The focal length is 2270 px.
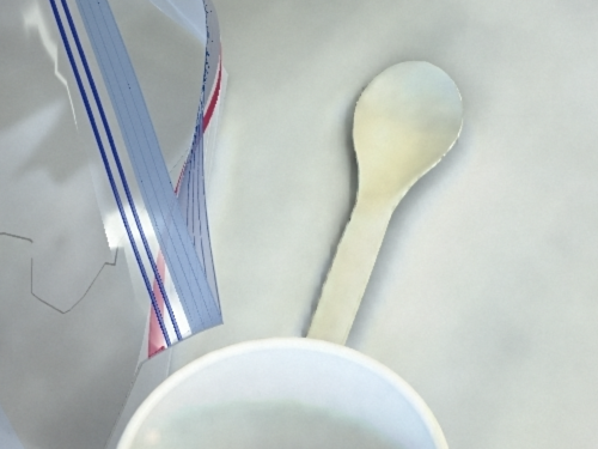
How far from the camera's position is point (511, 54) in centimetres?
79.6

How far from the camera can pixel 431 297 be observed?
2.427 ft

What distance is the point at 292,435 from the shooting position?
24.78 inches

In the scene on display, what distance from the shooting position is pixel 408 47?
2.621 feet

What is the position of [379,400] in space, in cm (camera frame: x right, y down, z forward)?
(2.1, 4.7, 60.1)

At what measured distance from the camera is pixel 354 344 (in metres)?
0.731

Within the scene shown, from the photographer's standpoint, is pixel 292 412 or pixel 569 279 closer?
pixel 292 412

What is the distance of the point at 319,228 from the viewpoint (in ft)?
2.482

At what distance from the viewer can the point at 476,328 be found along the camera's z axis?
73.3 centimetres

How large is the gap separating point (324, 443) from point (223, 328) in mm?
113

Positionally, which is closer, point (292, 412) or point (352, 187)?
point (292, 412)

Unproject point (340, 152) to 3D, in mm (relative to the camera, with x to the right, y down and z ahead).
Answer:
(14, -24, 774)

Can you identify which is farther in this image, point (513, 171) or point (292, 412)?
point (513, 171)

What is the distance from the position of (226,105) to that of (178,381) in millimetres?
209

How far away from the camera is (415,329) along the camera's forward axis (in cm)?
73.3

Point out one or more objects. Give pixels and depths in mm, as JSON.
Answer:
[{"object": "wooden spoon", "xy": [414, 120], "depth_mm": 777}]
